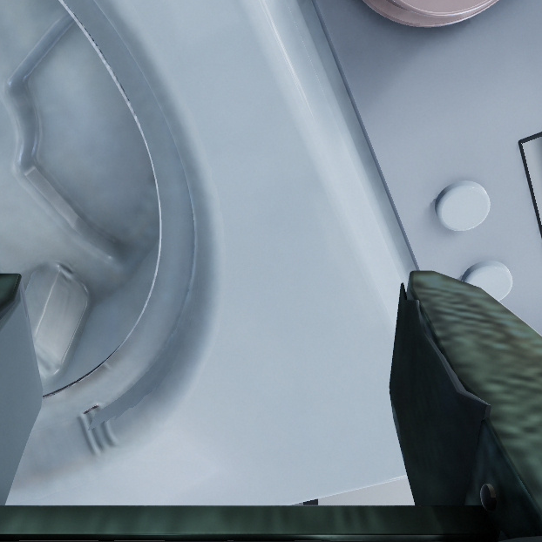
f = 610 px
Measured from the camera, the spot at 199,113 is 15.9 cm away.
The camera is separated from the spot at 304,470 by 24.3 cm.
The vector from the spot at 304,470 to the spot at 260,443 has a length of 2.3 cm.
